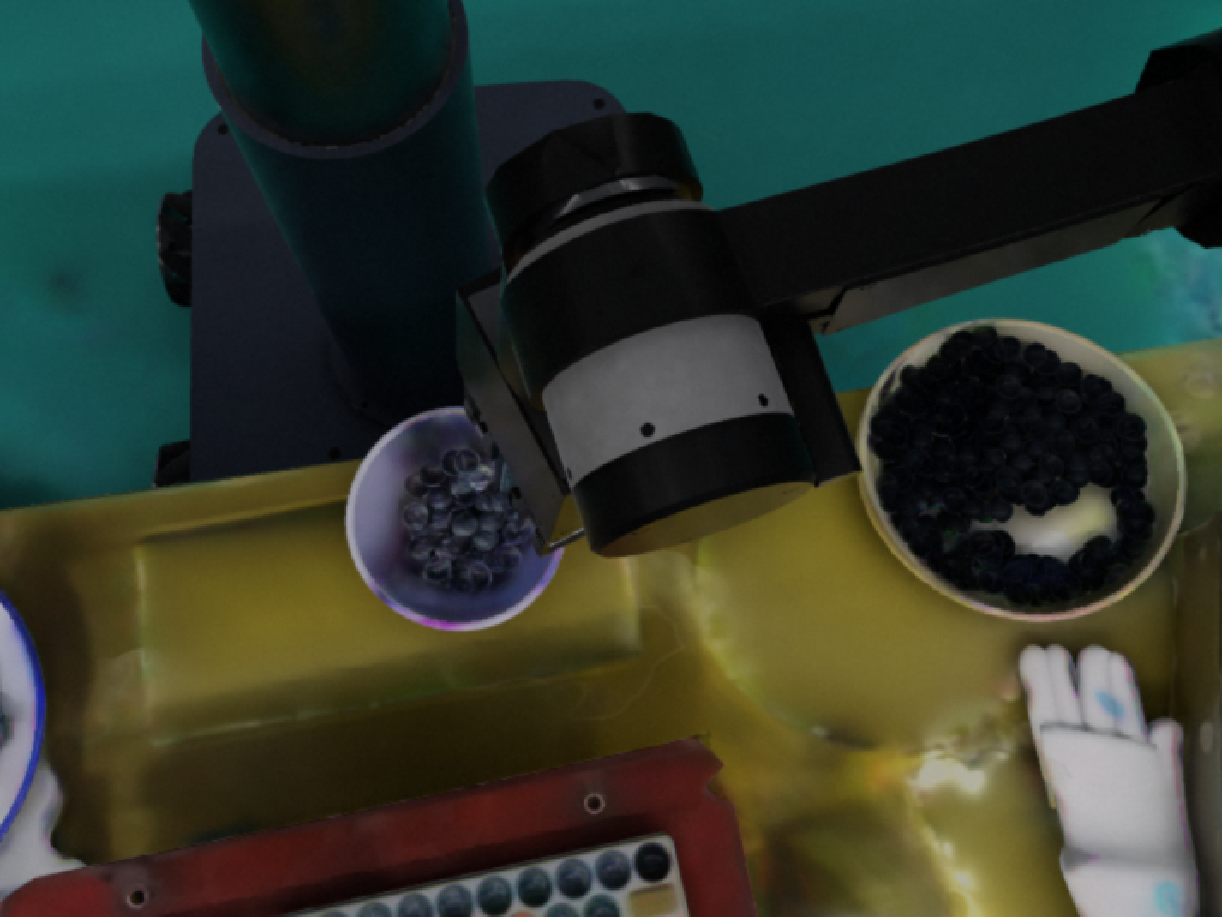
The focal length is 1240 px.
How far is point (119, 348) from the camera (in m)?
1.565
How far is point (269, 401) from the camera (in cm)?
125.7
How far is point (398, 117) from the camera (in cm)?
70.4
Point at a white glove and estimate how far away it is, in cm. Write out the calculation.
Pixel: (1137, 845)
Edge pixels: (1047, 795), (1182, 766)
Apparent size = sqrt((1182 - 1047)**2 + (795 - 766)**2) = 138 px
Actual size ~ 7.3 cm
Depth = focal length * actual size / apparent size = 1240 * 7.3 / 138 = 65.6 cm
